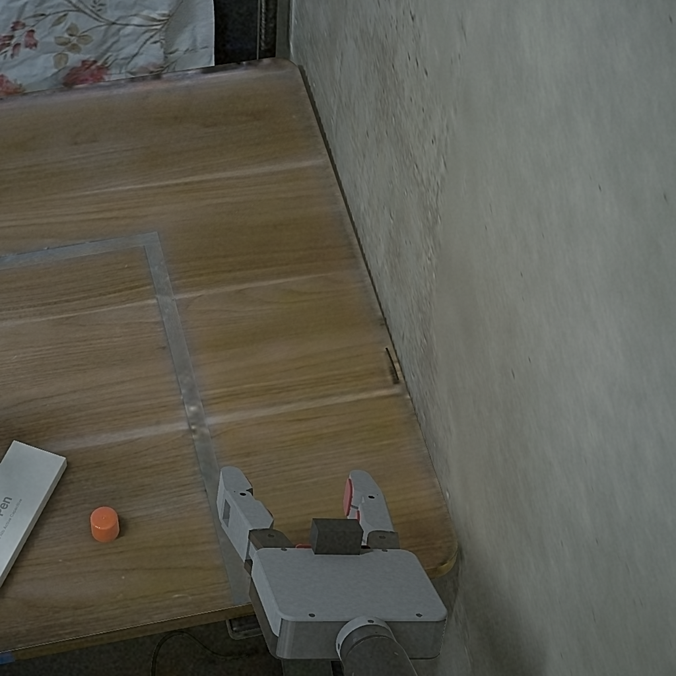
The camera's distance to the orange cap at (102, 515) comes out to 1.67 meters.
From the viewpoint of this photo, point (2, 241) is 1.91 meters away.
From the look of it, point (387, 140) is 1.74 meters from the camera.
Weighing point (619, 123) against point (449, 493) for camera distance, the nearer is point (619, 123).
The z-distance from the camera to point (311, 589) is 1.37 meters.
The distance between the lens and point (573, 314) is 1.24 meters.
